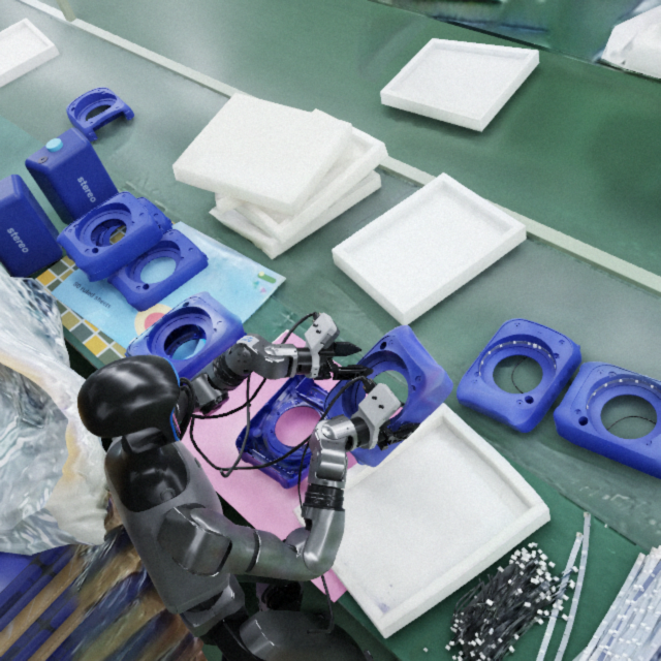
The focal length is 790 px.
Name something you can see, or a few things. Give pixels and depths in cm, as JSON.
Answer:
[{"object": "stacked white tray", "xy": [246, 164], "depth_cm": 191.3}, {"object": "blue housing", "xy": [394, 351], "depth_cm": 141.2}, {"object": "foam tray", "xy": [446, 223], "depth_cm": 185.7}]

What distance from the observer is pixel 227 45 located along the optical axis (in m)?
2.727

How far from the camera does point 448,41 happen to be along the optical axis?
2303 millimetres

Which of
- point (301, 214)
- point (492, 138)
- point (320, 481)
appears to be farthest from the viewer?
point (492, 138)

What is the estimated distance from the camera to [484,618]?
4.188 ft

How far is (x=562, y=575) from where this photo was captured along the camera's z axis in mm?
1299

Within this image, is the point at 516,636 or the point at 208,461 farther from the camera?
the point at 208,461

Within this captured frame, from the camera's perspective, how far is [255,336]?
139.4cm

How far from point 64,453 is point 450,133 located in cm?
131.0

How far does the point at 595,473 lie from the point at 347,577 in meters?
0.479

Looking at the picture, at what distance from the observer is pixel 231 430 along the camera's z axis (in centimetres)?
164.9

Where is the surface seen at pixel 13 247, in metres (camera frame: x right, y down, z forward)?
(-0.823, -0.216, 2.059)

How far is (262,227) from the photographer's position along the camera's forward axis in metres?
1.954

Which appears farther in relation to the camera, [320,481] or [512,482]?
[512,482]

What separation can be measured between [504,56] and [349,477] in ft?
4.501

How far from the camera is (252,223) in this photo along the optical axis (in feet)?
6.739

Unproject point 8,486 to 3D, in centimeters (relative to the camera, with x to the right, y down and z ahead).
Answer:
(-59.8, 29.1, 147.1)

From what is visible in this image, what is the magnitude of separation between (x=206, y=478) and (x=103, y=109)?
181.7cm
